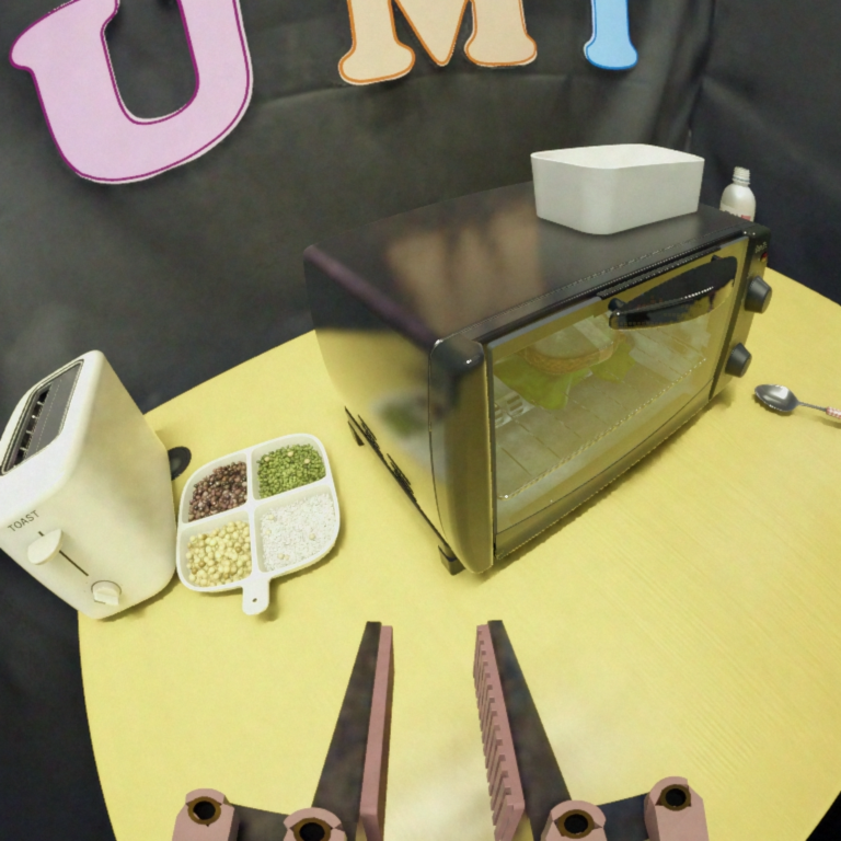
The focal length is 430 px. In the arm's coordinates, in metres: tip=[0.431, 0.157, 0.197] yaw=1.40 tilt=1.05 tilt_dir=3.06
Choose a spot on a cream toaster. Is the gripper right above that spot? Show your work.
Cream toaster: at (55, 444)
Spot straight below the gripper: (468, 724)
Gap right in the picture: about -0.297 m
Gap up in the picture: about 0.138 m
Picture right, in the arm's axes = (cos(yaw), sin(yaw)) = (cos(1.40), sin(1.40)) = (0.170, 0.985)
Picture up, in the arm's axes = (-sin(yaw), cos(yaw)) = (-0.985, 0.170)
Move = gap right * picture right + gap up * picture up = -0.297 * (0.170, 0.985) + 0.138 * (-0.985, 0.170) = (-0.186, -0.269) m
Goal = tip + move = (0.431, 0.157) + (-0.186, -0.269) = (0.245, -0.112) m
Distance to move = sqrt((-0.186)^2 + (-0.269)^2) = 0.327 m
Lined up (within 0.02 m)? 0.327 >= 0.02, so no
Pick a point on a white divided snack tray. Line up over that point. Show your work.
White divided snack tray: at (245, 514)
Spot straight below the gripper: (468, 724)
Gap right in the picture: about -0.194 m
Gap up in the picture: about 0.178 m
Picture right, in the arm's axes = (cos(yaw), sin(yaw)) = (cos(1.40), sin(1.40)) = (0.170, 0.985)
Picture up, in the arm's axes = (-sin(yaw), cos(yaw)) = (-0.985, 0.170)
Move = gap right * picture right + gap up * picture up = -0.194 * (0.170, 0.985) + 0.178 * (-0.985, 0.170) = (-0.208, -0.161) m
Goal = tip + move = (0.431, 0.157) + (-0.208, -0.161) = (0.223, -0.004) m
Distance to move = sqrt((-0.208)^2 + (-0.161)^2) = 0.263 m
Lined up before the move (within 0.02 m)? 0.263 >= 0.02, so no
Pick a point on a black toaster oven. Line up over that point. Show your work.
Black toaster oven: at (612, 334)
Spot straight below the gripper: (468, 724)
Gap right in the picture: about 0.102 m
Gap up in the picture: about 0.159 m
Picture right, in the arm's axes = (cos(yaw), sin(yaw)) = (cos(1.40), sin(1.40)) = (0.170, 0.985)
Picture up, in the arm's axes = (-sin(yaw), cos(yaw)) = (-0.985, 0.170)
Move = gap right * picture right + gap up * picture up = 0.102 * (0.170, 0.985) + 0.159 * (-0.985, 0.170) = (-0.139, 0.128) m
Goal = tip + move = (0.431, 0.157) + (-0.139, 0.128) = (0.292, 0.285) m
Distance to move = sqrt((-0.139)^2 + 0.128^2) = 0.189 m
Lined up before the move (within 0.02 m)? 0.189 >= 0.02, so no
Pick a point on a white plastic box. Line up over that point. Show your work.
White plastic box: at (647, 181)
Spot straight below the gripper: (468, 724)
Gap right in the picture: about 0.163 m
Gap up in the picture: about 0.253 m
Picture right, in the arm's axes = (cos(yaw), sin(yaw)) = (cos(1.40), sin(1.40)) = (0.170, 0.985)
Picture up, in the arm's axes = (-sin(yaw), cos(yaw)) = (-0.985, 0.170)
Move = gap right * picture right + gap up * picture up = 0.163 * (0.170, 0.985) + 0.253 * (-0.985, 0.170) = (-0.221, 0.204) m
Goal = tip + move = (0.431, 0.157) + (-0.221, 0.204) = (0.210, 0.361) m
Distance to move = sqrt((-0.221)^2 + 0.204^2) = 0.301 m
Lined up before the move (within 0.02 m)? 0.301 >= 0.02, so no
